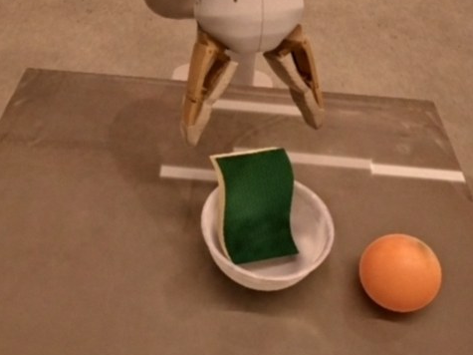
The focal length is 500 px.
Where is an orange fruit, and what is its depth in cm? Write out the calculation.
Pixel: (412, 282)
Opposite edges: (400, 234), (400, 311)
Size in pixels = 311 − 234 = 77 px
Real size ≈ 7.3 cm
Distance = focal length × real size / size in pixels = 500 × 7.3 / 77 = 47.4 cm
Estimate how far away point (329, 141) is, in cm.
67.0
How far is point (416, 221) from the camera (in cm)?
58.2
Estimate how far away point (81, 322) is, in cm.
47.5
